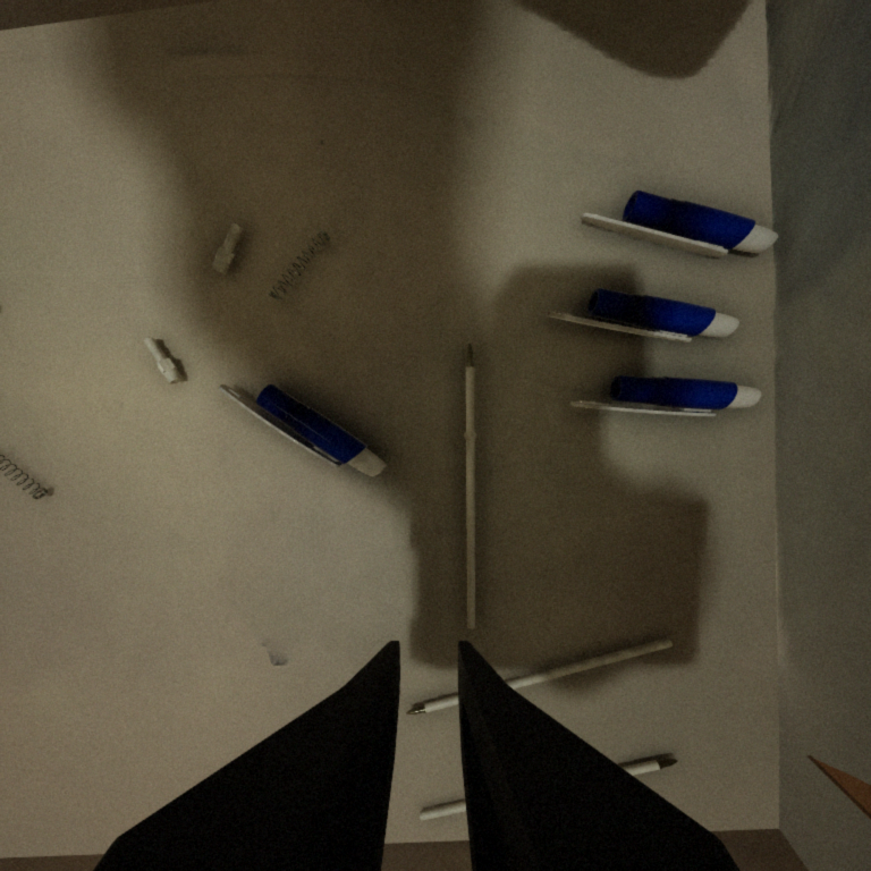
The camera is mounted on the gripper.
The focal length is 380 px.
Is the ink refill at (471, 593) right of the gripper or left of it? right
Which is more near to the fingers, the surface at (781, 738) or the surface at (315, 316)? surface at (315, 316)
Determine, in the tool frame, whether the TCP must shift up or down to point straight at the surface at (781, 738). down
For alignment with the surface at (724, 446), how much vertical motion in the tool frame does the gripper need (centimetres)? 6 up
